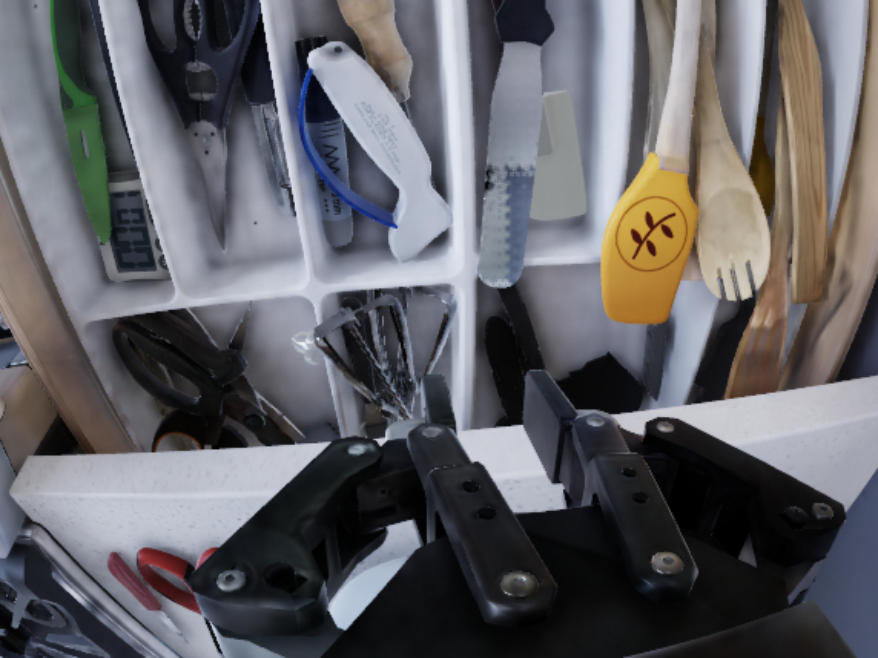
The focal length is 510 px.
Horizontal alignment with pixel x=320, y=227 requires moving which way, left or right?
To reach pixel x=320, y=227, the hand has to go left.

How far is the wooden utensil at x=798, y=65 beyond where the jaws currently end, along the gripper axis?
The remaining forward travel before the fingers are even with the wooden utensil at x=798, y=65 is 114 millimeters.

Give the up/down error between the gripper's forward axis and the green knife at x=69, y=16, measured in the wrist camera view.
Looking through the wrist camera, the vertical separation between the gripper's forward line and the green knife at x=69, y=16 is 195 millimeters up.

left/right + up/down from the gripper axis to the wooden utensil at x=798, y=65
Aligning the claw with the wooden utensil at x=798, y=65 in the gripper frame takes 235 millimeters right and 177 millimeters up.

